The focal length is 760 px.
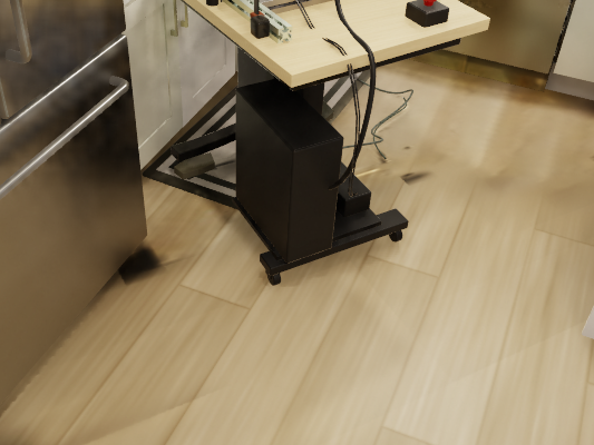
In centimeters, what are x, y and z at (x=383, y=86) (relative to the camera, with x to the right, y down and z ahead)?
(35.7, -56.0, 310.9)

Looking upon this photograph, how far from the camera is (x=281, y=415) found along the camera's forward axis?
187.9 centimetres

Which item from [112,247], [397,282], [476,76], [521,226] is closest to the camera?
[112,247]

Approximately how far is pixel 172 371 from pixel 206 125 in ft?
3.695

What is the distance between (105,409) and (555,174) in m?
1.751

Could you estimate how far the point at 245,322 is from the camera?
82.85 inches

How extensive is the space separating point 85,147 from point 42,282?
1.106 feet

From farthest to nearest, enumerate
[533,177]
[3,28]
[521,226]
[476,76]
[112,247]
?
[476,76] > [533,177] > [521,226] > [112,247] > [3,28]

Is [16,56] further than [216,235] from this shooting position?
No

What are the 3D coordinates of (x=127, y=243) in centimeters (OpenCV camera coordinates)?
(-48.2, 5.9, 216.0)

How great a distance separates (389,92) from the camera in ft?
10.035

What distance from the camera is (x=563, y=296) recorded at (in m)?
2.244

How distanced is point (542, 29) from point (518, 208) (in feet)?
2.735

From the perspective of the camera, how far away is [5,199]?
158.4 cm

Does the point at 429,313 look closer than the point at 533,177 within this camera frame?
Yes

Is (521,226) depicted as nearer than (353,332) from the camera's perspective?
No

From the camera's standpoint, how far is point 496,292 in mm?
2244

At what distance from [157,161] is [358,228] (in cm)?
79.0

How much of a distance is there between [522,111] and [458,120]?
0.283m

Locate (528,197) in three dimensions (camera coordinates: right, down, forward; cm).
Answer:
(79.5, -8.6, 259.7)

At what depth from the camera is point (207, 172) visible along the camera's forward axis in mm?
2589

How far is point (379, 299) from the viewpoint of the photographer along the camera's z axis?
2195 mm

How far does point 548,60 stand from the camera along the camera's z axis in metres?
3.007
